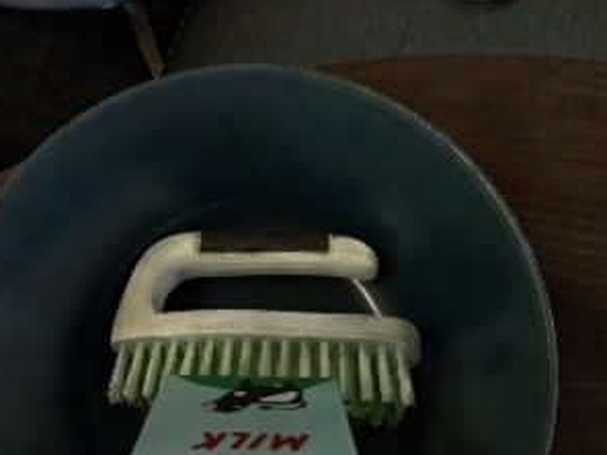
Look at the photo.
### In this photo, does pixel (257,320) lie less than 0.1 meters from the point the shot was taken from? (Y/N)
N

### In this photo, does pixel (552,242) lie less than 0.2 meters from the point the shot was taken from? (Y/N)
N

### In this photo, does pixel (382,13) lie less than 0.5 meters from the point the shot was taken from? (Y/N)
N

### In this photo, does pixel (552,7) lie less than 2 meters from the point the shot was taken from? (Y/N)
Y

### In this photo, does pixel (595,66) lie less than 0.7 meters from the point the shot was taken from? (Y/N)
Y

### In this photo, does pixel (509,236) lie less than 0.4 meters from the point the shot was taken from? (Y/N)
Y

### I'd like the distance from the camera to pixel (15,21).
1.517 meters

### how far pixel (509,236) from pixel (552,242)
0.078 meters

